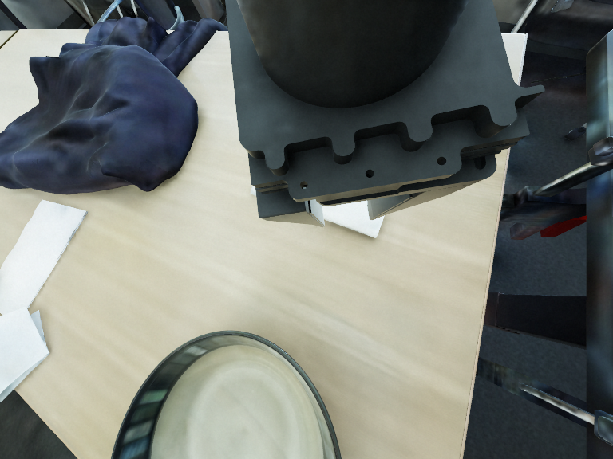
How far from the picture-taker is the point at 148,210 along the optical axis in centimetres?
32.2

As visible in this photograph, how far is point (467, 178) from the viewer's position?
63 mm

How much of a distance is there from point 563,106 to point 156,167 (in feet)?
5.959

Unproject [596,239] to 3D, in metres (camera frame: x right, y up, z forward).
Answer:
(0.258, -0.009, 0.167)

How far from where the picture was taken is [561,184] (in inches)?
7.59

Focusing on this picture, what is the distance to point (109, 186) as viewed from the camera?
13.47 inches

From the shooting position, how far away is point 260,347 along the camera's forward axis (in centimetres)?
18.6

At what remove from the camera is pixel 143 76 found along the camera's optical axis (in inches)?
13.11

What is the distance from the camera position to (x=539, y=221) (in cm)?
25.4

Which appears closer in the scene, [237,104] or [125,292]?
[237,104]

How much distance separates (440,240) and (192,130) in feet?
1.435

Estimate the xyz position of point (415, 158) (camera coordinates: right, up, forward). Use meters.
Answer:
(0.032, 0.020, 0.055)

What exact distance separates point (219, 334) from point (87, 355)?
252mm

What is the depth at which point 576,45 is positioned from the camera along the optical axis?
2.500ft

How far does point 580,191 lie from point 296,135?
1.125 feet

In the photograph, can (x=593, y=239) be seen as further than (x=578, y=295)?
No
